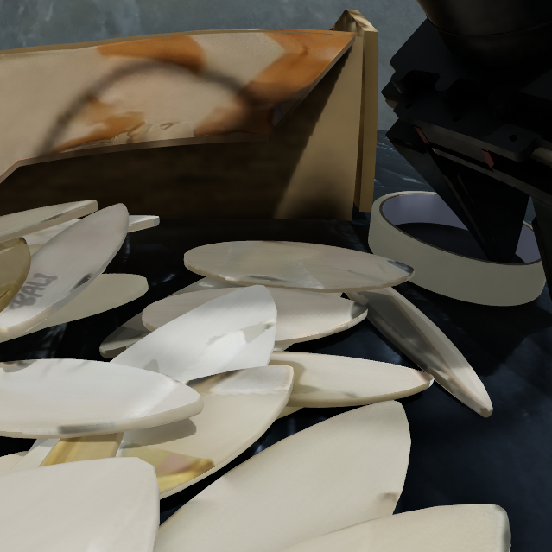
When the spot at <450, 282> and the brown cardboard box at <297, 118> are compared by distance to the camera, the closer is the spot at <450, 282>.
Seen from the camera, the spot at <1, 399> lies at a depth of 9 cm.
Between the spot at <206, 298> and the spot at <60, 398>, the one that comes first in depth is the spot at <60, 398>.
